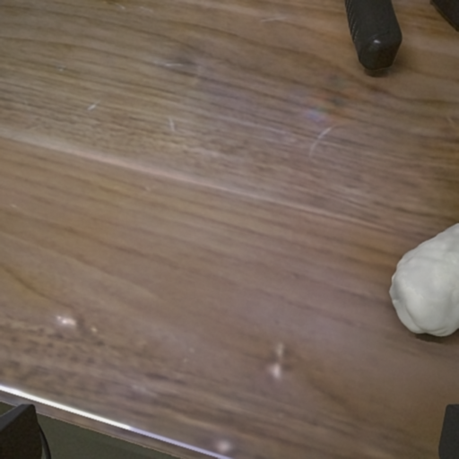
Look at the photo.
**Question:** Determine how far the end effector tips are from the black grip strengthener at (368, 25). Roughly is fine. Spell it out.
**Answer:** twenty centimetres

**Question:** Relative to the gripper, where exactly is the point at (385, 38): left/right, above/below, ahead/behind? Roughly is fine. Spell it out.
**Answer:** seven centimetres right / eight centimetres up / sixteen centimetres forward

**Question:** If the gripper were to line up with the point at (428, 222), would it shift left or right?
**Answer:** right

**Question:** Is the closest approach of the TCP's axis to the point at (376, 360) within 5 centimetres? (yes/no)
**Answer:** no

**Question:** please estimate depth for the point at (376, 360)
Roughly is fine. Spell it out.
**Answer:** nineteen centimetres

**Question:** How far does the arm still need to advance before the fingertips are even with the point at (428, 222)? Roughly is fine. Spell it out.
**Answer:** eleven centimetres

